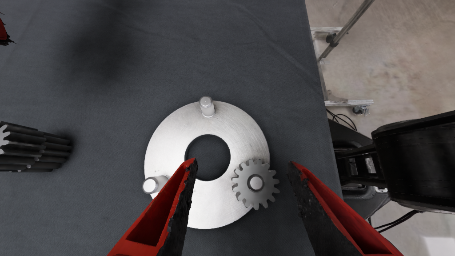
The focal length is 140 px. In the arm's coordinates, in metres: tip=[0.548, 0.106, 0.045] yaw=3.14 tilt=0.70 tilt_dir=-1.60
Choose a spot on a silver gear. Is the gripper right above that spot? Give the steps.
Silver gear: at (268, 179)
Where the gripper would land: (237, 169)
Gap right in the image ≈ 0.025 m
Gap up in the image ≈ -0.008 m
Image right, in the arm's axes = (cos(yaw), sin(yaw)) = (cos(3.14), sin(3.14)) = (-1.000, 0.002)
Image up, in the arm's axes = (-sin(yaw), cos(yaw)) = (-0.002, -1.000)
Move = gap right × image right + gap up × image up = 0.025 × (-1.000, 0.002) + (-0.008) × (-0.002, -1.000) = (-0.025, 0.008) m
Goal = tip + move = (0.548, 0.106) + (-0.025, 0.008) = (0.523, 0.114) m
Length of the move = √((-0.025)² + 0.008²) = 0.026 m
Lined up (within 0.02 m)? 0.026 ≥ 0.02, so no
